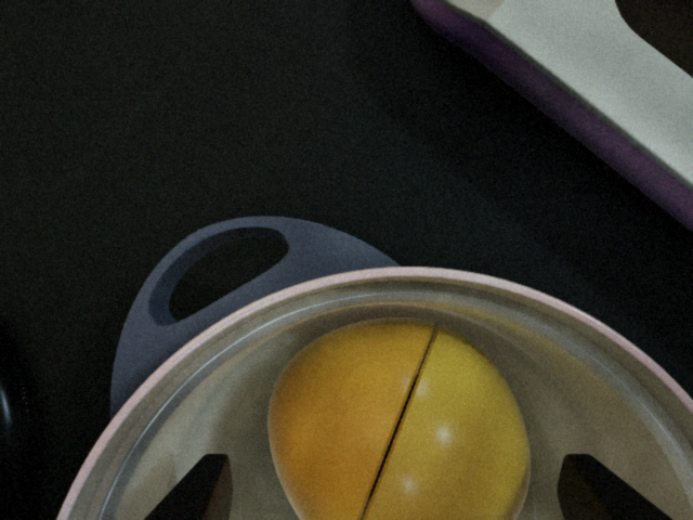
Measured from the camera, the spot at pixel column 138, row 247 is 5.5 inches away.
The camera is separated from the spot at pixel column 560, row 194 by 5.5 inches.
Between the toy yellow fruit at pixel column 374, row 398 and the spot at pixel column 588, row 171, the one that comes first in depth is the toy yellow fruit at pixel column 374, row 398.
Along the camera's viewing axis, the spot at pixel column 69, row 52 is 5.7 inches out.
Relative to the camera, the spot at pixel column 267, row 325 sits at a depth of 3.4 inches.
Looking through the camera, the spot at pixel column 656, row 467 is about 3.6 inches away.
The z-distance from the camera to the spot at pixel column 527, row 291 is 3.1 inches.
